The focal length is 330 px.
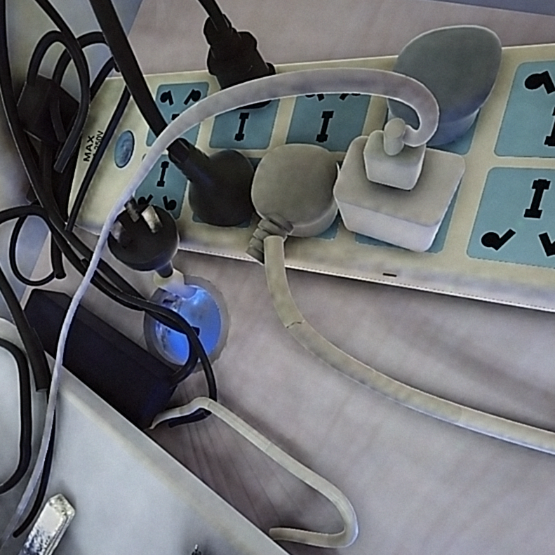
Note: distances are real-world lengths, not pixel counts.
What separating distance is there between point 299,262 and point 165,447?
0.146 m

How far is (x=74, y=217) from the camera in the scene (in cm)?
18.9

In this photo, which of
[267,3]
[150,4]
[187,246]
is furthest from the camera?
[150,4]

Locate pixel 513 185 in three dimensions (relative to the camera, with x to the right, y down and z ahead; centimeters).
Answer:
(8.5, -3.1, 14.3)

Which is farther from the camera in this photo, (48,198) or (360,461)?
(48,198)

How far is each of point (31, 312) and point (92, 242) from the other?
0.218 ft

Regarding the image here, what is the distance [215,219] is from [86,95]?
0.352 feet

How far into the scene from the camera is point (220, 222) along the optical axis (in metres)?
0.166

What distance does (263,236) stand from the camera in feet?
0.452

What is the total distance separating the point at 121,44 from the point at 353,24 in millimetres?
152

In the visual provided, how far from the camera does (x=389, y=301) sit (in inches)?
6.98

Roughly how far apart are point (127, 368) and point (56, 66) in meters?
0.183

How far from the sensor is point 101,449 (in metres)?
0.140

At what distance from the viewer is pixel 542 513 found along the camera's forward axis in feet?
0.476

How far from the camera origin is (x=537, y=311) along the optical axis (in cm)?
16.2

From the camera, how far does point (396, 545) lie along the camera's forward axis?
0.502 feet

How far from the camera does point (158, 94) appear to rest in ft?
0.642

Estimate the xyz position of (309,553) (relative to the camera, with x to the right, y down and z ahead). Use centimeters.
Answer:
(1.7, 15.1, 16.0)

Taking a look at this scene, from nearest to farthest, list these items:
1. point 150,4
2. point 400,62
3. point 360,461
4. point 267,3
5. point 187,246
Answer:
1. point 400,62
2. point 360,461
3. point 187,246
4. point 267,3
5. point 150,4

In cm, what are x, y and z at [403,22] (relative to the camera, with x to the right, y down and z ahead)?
(6.1, -12.8, 20.4)

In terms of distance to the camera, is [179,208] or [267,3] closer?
[179,208]

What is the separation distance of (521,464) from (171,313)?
17.8 centimetres

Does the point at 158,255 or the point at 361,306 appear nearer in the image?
the point at 158,255
